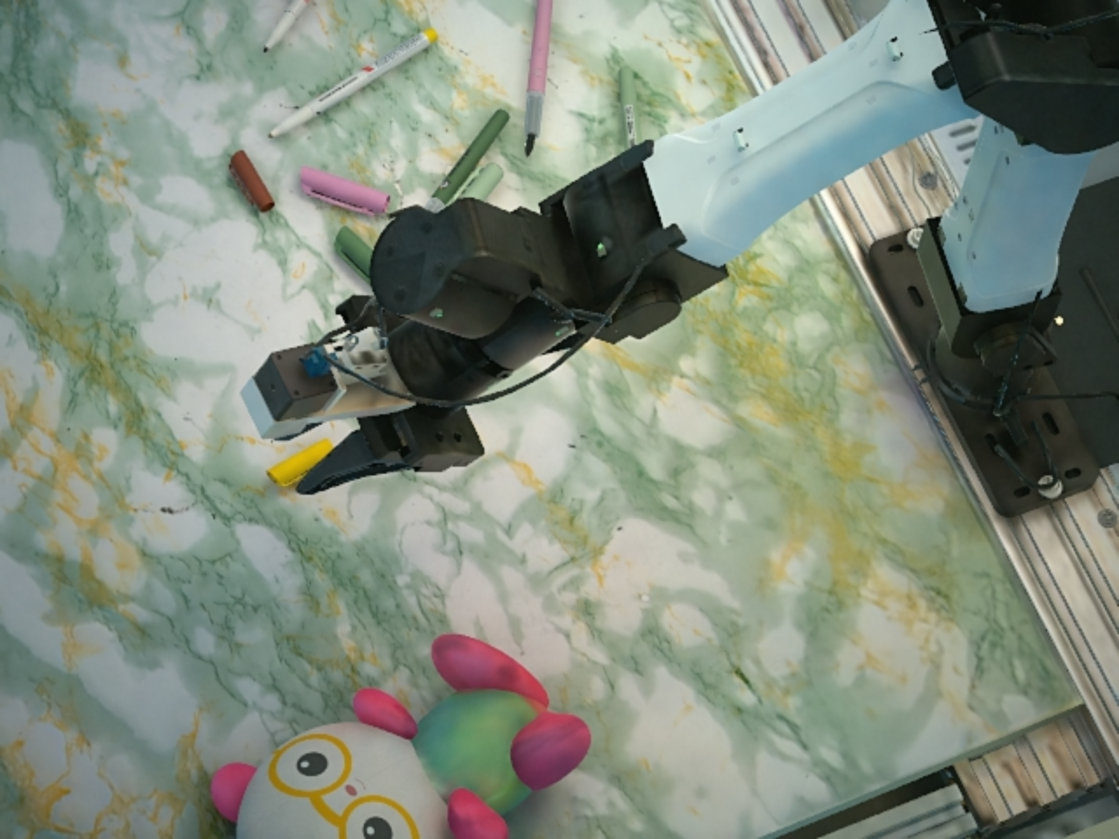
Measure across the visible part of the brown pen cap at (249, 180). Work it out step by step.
Actual size ≈ 4.1 cm
Opposite edges: (234, 155), (267, 211)
Size in pixels = √((267 − 234)² + (211 − 155)²) = 65 px
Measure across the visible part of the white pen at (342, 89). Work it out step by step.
Actual size ≈ 13.2 cm
Opposite edges: (269, 136), (436, 31)
Size in pixels = √((436 − 269)² + (136 − 31)²) = 197 px
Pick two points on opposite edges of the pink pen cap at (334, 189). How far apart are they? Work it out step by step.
Actual size ≈ 5.8 cm
Opposite edges: (300, 178), (387, 207)
Size in pixels = √((387 − 300)² + (207 − 178)²) = 92 px
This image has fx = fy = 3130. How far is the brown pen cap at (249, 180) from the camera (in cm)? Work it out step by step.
Distance = focal length × actual size ÷ size in pixels = 3130 × 4.1 ÷ 65 = 197.4 cm
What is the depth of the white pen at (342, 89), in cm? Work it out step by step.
Distance = focal length × actual size ÷ size in pixels = 3130 × 13.2 ÷ 197 = 209.7 cm
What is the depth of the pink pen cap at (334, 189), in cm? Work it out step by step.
Distance = focal length × actual size ÷ size in pixels = 3130 × 5.8 ÷ 92 = 197.3 cm
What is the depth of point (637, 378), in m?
1.925
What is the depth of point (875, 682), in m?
1.853
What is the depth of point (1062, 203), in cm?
171.3
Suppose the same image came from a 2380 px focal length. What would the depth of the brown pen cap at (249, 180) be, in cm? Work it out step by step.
Distance = focal length × actual size ÷ size in pixels = 2380 × 4.1 ÷ 65 = 150.1 cm
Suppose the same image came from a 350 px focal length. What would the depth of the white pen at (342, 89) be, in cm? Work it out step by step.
Distance = focal length × actual size ÷ size in pixels = 350 × 13.2 ÷ 197 = 23.5 cm
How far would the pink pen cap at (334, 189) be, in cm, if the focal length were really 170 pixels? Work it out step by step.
Distance = focal length × actual size ÷ size in pixels = 170 × 5.8 ÷ 92 = 10.7 cm
